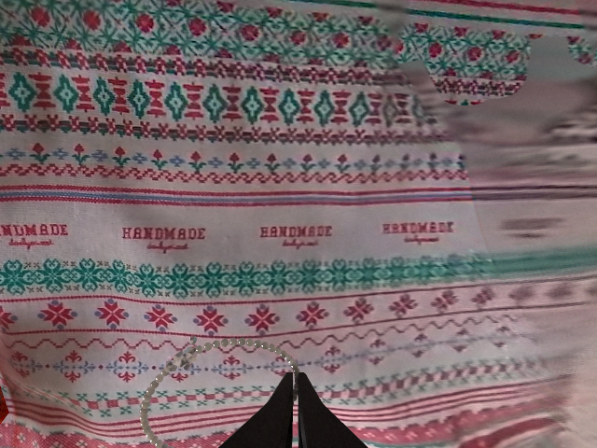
Q1. How far is it from pixel column 290, row 382 over to the white pearl bracelet located at column 189, row 356? Report lengths in inches.
A1. 1.6

Q2. From the camera's viewpoint, is pixel column 290, row 382 closer in than pixel column 279, row 436?
A2. no

Q3. So is the white pearl bracelet located at column 189, row 356 further from the camera than 8 in, would you say?
A3. no

Q4. I want to know how far pixel column 192, row 337 is from pixel column 231, row 445. Report lengths in inches.
A4. 1.9

Q5. what depth is pixel column 208, row 348 at
Report lengths in inches.
A5. 4.9

Q6. So how far away from us is pixel column 192, row 337 in this picture? Report lengths in inches.
A6. 4.8

